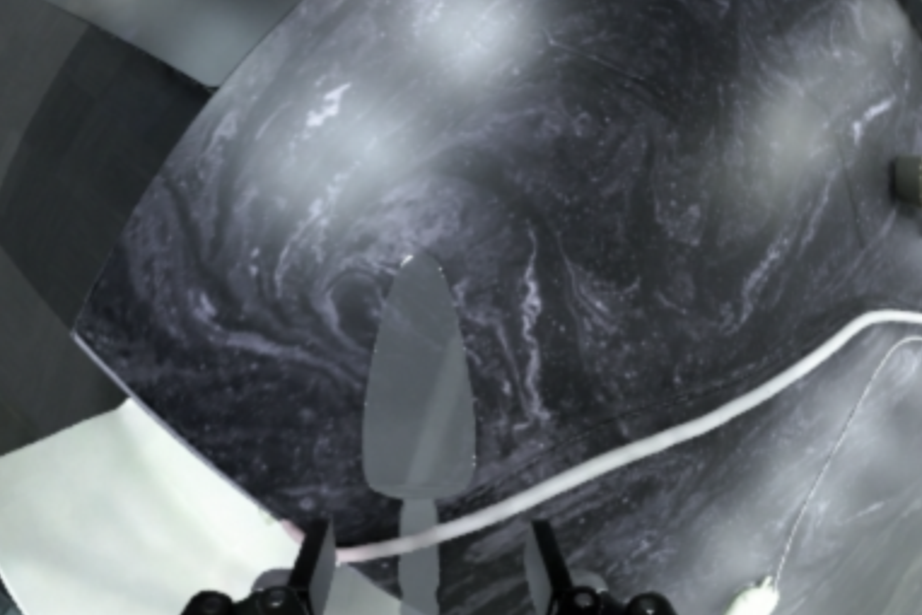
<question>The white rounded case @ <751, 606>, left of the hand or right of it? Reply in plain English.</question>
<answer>Right for the white rounded case @ <751, 606>.</answer>
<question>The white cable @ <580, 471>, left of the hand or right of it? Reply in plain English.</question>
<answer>Right for the white cable @ <580, 471>.</answer>
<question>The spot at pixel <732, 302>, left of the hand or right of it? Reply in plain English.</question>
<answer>Right for the spot at pixel <732, 302>.</answer>
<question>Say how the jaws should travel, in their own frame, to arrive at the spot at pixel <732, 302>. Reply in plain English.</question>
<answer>Move the gripper 17.1 cm to the right, 7.9 cm up and 7.3 cm forward.</answer>
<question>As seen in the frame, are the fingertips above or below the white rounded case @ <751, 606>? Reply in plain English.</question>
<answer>In the frame, the fingertips are above the white rounded case @ <751, 606>.</answer>
